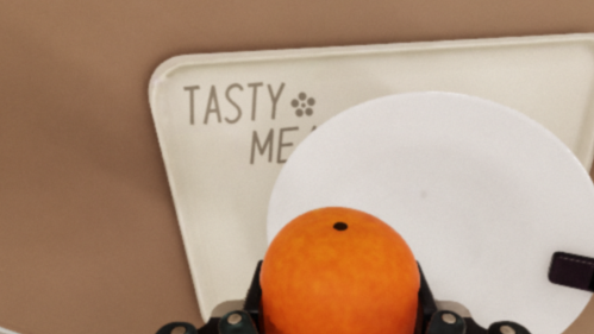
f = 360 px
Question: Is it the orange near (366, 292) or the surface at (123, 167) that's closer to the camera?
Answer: The orange near (366, 292).

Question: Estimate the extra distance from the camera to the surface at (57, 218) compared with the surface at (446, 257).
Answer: 6.2 centimeters.

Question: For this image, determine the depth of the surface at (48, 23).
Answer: 27.2 centimeters.

